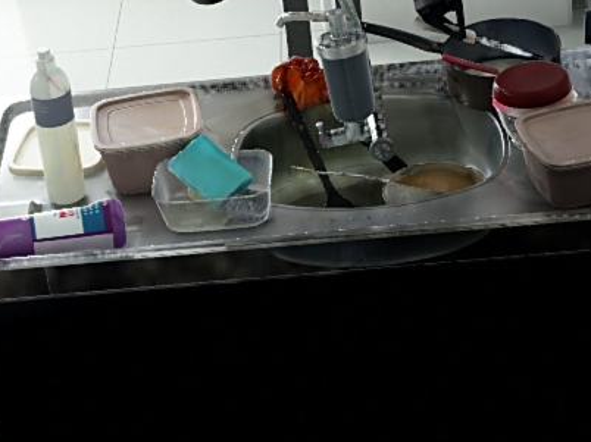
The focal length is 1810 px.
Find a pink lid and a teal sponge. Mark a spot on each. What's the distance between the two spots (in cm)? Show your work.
Pink lid: pixel (150, 116), depth ≈ 273.5 cm
Teal sponge: pixel (199, 174), depth ≈ 262.3 cm
Gap in the image plane ≈ 11.5 cm
Depth gap = 273.5 − 262.3 = 11.2 cm
Distance = √(gap in the image plane² + depth gap²) = √(11.5² + 11.2²) = 16.1 cm
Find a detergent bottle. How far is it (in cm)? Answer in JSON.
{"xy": [71, 179], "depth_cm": 267.2}
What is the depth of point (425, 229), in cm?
248.7
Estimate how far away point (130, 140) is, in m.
2.676
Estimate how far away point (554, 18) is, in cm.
479.3
